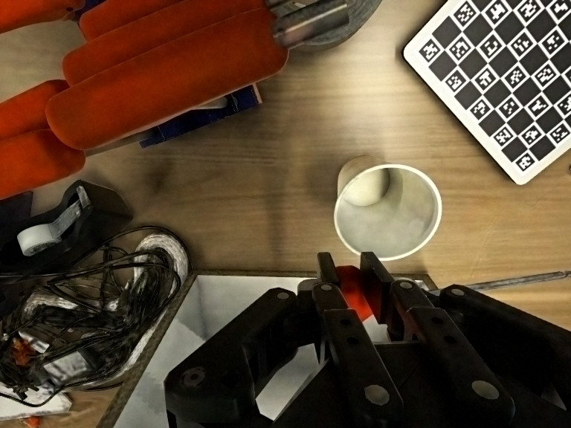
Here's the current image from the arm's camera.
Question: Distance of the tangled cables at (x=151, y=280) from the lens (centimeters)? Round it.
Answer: 41 cm.

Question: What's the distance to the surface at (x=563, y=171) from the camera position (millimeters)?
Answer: 347 mm.

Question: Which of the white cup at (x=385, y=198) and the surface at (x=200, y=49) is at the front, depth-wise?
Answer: The surface at (x=200, y=49).

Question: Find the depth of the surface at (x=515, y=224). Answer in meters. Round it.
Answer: 0.37 m.

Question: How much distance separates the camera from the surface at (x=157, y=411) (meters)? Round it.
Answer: 0.29 m.

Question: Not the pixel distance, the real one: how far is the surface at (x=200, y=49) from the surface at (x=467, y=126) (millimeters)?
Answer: 308 mm.

